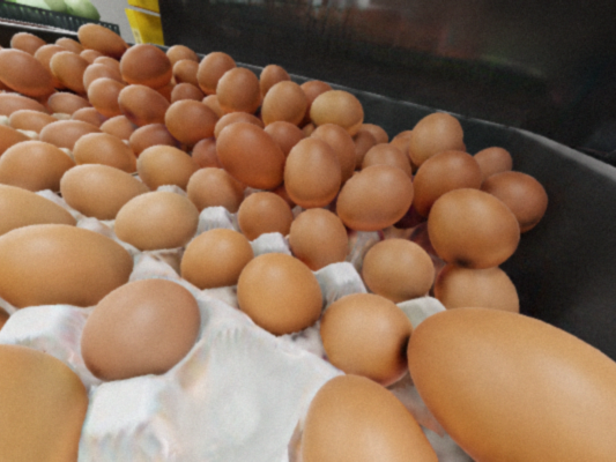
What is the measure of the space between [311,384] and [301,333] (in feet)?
0.07

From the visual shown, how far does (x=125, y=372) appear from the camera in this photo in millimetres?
78

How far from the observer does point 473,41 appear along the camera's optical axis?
0.964 ft

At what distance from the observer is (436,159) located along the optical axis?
6.38 inches

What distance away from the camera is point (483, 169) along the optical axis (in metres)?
0.23

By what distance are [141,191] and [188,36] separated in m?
0.47

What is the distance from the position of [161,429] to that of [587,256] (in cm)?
18.6

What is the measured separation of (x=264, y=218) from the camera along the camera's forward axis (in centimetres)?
15.6

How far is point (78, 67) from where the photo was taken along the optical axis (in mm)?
273

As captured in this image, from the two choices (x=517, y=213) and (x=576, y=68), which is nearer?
(x=517, y=213)

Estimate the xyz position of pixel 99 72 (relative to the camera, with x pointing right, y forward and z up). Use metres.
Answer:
(-0.239, 0.265, 0.182)

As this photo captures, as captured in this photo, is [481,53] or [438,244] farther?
[481,53]

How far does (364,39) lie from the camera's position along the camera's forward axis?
34.0 centimetres

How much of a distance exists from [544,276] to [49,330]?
22.8cm

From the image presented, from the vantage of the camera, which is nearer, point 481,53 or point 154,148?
point 154,148

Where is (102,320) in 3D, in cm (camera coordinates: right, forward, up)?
(-7.1, 8.0, -3.1)

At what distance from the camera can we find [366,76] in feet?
1.18
